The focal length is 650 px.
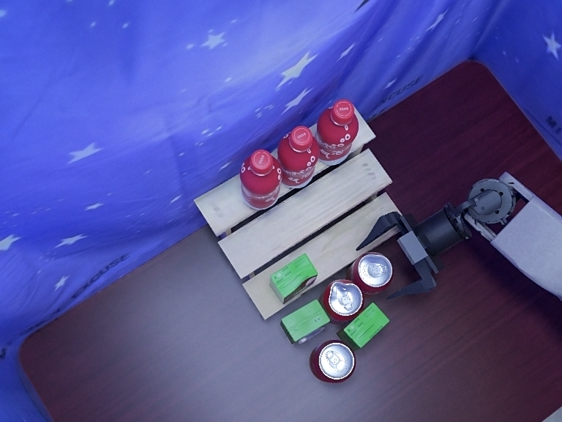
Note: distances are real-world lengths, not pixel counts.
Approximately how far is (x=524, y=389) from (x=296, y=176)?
22.12 inches

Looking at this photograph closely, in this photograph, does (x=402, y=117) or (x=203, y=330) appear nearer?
(x=203, y=330)

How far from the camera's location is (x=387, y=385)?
110.0 cm

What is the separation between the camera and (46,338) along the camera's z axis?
1096 millimetres

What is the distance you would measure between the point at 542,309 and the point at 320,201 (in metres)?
0.45

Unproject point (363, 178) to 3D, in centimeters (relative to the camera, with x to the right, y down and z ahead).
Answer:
(13.6, -5.4, 106.8)

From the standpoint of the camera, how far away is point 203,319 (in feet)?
3.65

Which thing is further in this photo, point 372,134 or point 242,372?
point 242,372

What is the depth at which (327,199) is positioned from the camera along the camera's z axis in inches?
41.59

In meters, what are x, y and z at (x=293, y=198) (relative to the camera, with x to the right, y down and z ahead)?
(0.020, -0.020, 1.054)

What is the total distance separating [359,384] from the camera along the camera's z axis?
109.9cm

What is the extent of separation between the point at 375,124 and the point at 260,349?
1.523 ft

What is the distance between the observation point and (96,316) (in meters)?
1.11

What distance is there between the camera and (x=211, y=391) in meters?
1.09

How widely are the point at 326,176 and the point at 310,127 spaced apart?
9.2cm

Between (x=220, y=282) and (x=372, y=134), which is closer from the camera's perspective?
(x=372, y=134)

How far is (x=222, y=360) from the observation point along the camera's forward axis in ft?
3.60
